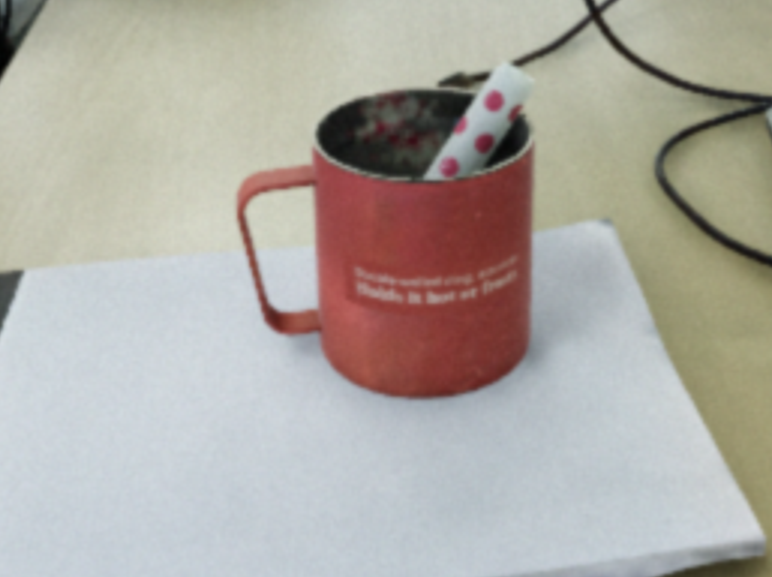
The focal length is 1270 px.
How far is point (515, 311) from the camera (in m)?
0.482
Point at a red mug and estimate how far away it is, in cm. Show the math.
Position in the image: (443, 329)
Opposite edges: (386, 90), (386, 396)
Size in pixels = 396 - 90 = 306 px
Physical size ~ 12.1 cm
Depth = focal length * physical size / size in pixels = 1270 * 12.1 / 306 = 50.2 cm
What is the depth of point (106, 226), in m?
0.624
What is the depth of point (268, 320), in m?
0.493
